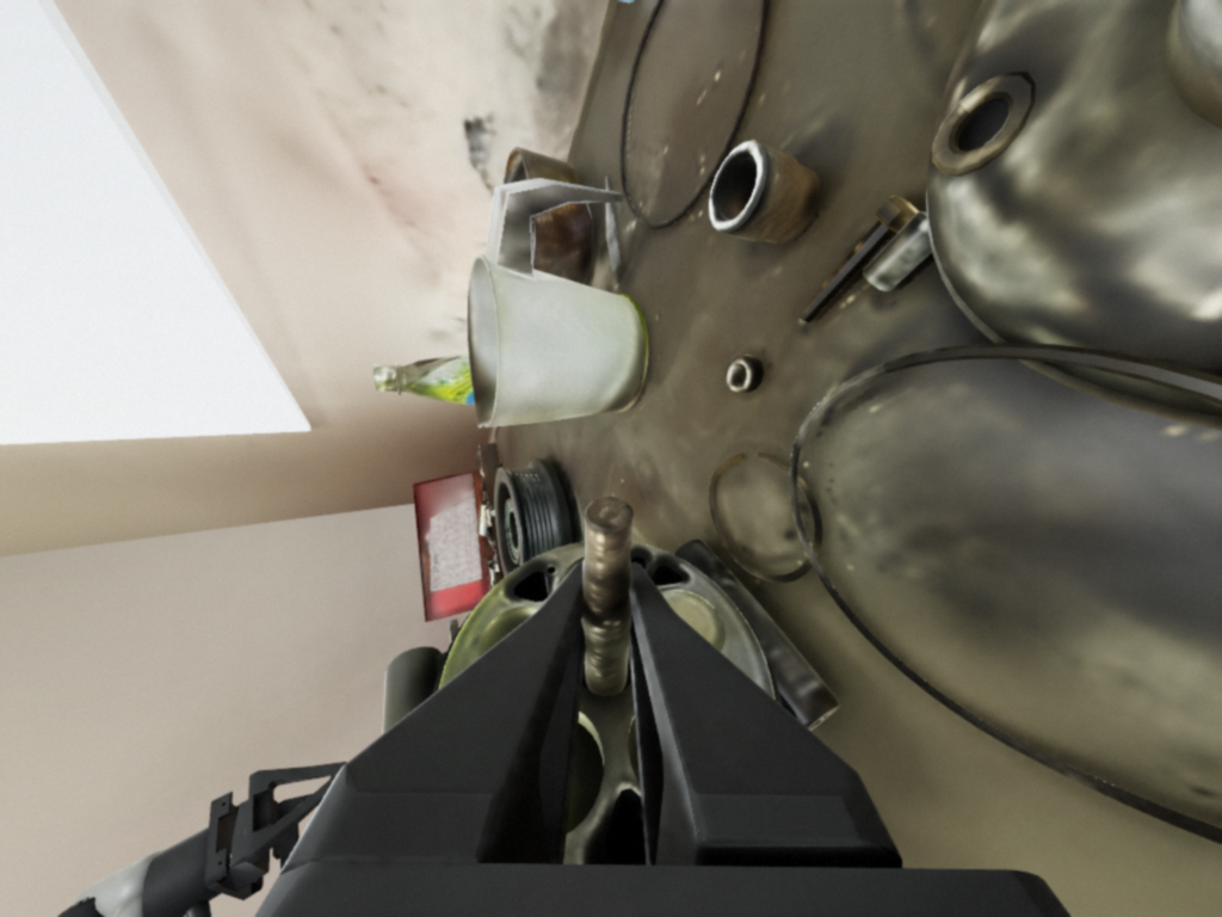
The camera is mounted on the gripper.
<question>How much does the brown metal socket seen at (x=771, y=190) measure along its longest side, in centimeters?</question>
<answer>3.4 cm</answer>
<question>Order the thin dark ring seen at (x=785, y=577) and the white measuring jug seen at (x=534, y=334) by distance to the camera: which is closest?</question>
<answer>the thin dark ring</answer>
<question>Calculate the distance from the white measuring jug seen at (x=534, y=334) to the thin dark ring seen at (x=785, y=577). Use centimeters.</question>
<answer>14.9 cm</answer>
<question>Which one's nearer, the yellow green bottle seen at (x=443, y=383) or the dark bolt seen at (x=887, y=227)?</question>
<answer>the dark bolt</answer>
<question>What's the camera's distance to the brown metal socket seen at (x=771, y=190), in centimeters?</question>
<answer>10.8 cm</answer>
